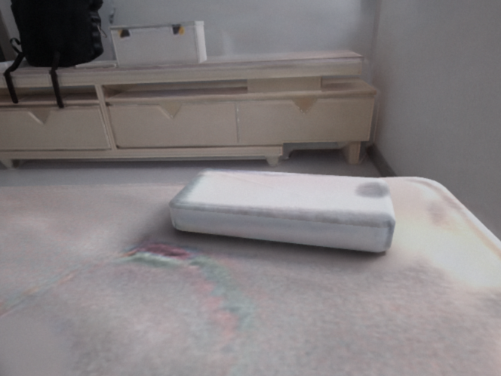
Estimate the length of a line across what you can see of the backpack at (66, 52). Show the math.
Actual span ≈ 38.9 cm
Edges: (12, 48), (100, 55)
Span in the image = √((100 − 12)² + (55 − 48)²) = 88 px
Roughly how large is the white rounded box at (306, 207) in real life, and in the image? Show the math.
Actual span ≈ 14.3 cm
Edges: (178, 193), (395, 217)
Span in the image = √((395 − 178)² + (217 − 193)²) = 218 px
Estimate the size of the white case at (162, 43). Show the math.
Actual span ≈ 36.7 cm
Edges: (114, 46), (205, 41)
Span in the image = √((205 − 114)² + (46 − 41)²) = 91 px
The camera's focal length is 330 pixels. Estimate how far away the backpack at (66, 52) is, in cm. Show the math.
Distance from the camera = focal length × actual span ÷ span in the image = 330 × 38.9 ÷ 88 = 145.9 cm
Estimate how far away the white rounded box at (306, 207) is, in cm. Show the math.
Distance from the camera = focal length × actual span ÷ span in the image = 330 × 14.3 ÷ 218 = 21.6 cm
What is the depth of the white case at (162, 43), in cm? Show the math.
Distance from the camera = focal length × actual span ÷ span in the image = 330 × 36.7 ÷ 91 = 133.1 cm
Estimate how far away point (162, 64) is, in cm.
135.6
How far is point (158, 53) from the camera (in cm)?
133.7
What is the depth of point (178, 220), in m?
0.226
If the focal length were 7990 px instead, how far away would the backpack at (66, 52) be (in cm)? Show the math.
Distance from the camera = focal length × actual span ÷ span in the image = 7990 × 38.9 ÷ 88 = 3531.9 cm
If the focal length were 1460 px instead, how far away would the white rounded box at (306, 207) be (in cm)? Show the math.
Distance from the camera = focal length × actual span ÷ span in the image = 1460 × 14.3 ÷ 218 = 95.8 cm
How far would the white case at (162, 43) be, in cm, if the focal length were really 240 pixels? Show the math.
Distance from the camera = focal length × actual span ÷ span in the image = 240 × 36.7 ÷ 91 = 96.8 cm
